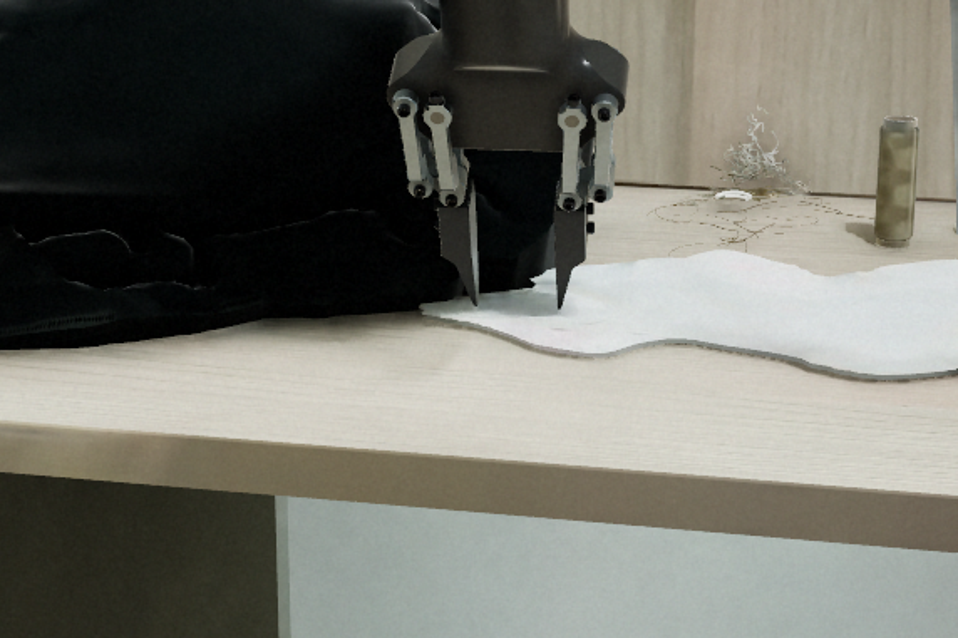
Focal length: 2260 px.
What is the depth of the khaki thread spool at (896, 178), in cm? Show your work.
True size ≈ 6.3 cm
Edge pixels: (893, 247), (900, 115)
Size in pixels = √((900 − 893)² + (247 − 115)²) = 132 px
Depth = focal length × true size / size in pixels = 2260 × 6.3 / 132 = 107.9 cm
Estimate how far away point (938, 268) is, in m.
1.022
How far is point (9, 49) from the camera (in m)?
1.016
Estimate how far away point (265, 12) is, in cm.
102.6
